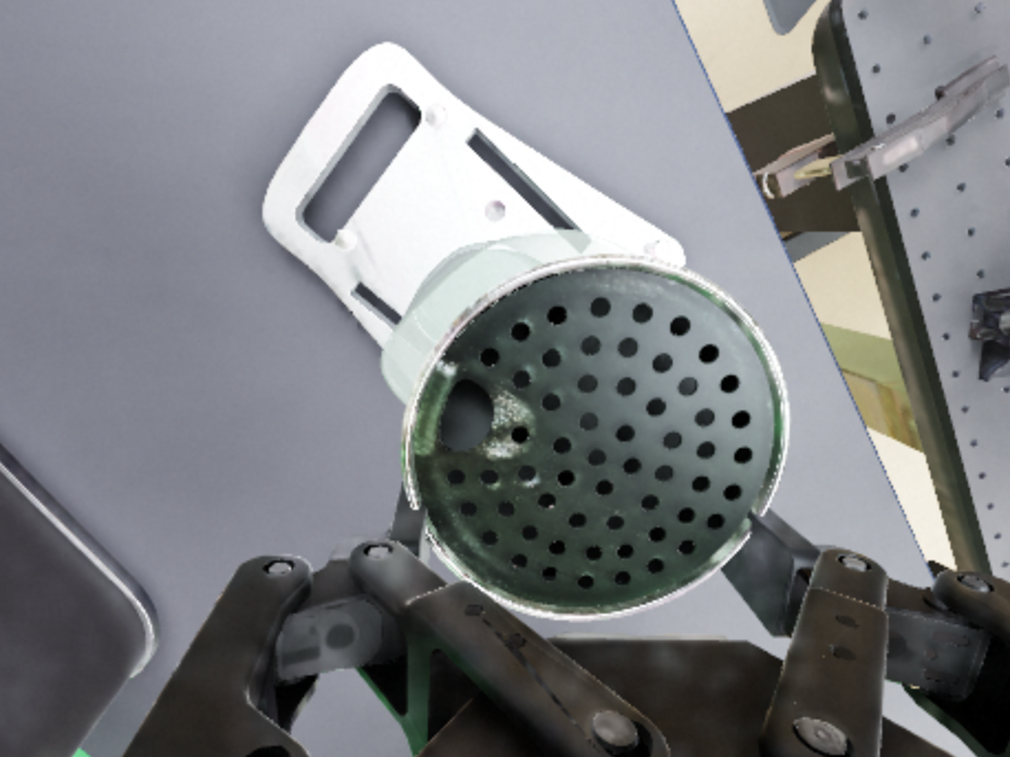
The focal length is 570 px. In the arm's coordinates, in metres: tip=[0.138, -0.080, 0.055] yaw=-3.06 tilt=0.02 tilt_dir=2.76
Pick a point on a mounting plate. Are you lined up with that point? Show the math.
Mounting plate: pixel (464, 190)
Spot straight below the gripper: (561, 487)
Gap right in the picture ~ -0.026 m
Gap up in the picture ~ 0.095 m
Picture right, in the arm's axes = (cos(yaw), sin(yaw)) = (cos(-3.06), sin(-3.06)) = (-0.997, -0.082)
Picture up, in the arm's axes = (-sin(yaw), cos(yaw)) = (0.082, -0.997)
Move = gap right * picture right + gap up * picture up = -0.026 * (-0.997, -0.082) + 0.095 * (0.082, -0.997) = (0.034, -0.093) m
Target = tip + move = (0.138, -0.080) + (0.034, -0.093) = (0.172, -0.173) m
Distance to move = sqrt(0.034**2 + (-0.093)**2) = 0.099 m
Lined up (within 0.02 m)? 0.099 >= 0.02, so no
